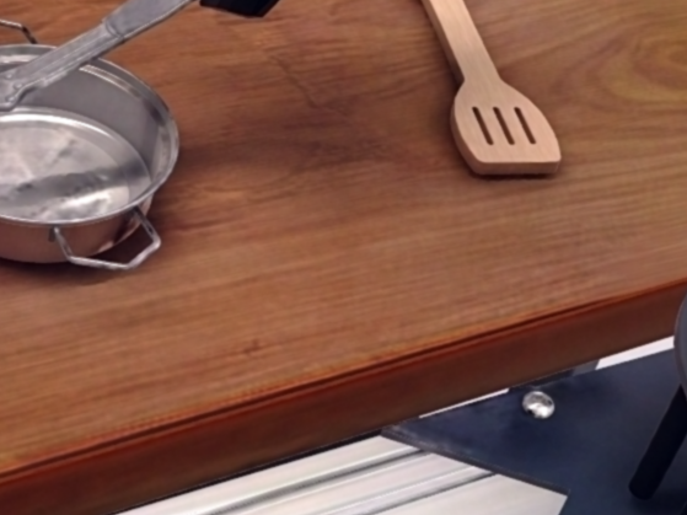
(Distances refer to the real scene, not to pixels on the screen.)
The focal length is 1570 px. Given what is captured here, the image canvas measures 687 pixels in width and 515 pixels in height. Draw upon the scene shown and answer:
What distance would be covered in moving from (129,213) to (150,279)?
1.05 inches

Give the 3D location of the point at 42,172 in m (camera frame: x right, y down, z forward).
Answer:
(-0.113, -0.032, 0.592)

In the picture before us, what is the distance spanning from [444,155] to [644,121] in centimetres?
10.4

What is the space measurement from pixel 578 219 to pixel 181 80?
6.83 inches

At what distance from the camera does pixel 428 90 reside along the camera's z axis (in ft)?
2.241

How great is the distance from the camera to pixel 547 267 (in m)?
0.614

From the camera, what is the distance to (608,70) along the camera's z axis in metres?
0.722

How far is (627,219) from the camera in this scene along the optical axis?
64.6 cm

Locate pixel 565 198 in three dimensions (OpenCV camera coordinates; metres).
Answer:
(0.092, -0.024, 0.648)

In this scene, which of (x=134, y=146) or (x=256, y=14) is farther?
(x=134, y=146)

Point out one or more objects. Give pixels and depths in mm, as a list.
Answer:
- grey knife (143, 7): 558 mm
- wooden spatula (527, 140): 655 mm

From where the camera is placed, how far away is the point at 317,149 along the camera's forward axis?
2.096ft

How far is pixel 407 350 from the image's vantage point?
56.6 centimetres

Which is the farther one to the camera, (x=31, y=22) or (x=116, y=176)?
(x=31, y=22)

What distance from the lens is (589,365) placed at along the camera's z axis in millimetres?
1147

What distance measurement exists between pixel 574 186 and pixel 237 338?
17.7 cm

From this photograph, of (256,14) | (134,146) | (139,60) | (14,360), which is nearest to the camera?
(14,360)

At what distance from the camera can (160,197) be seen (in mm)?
599
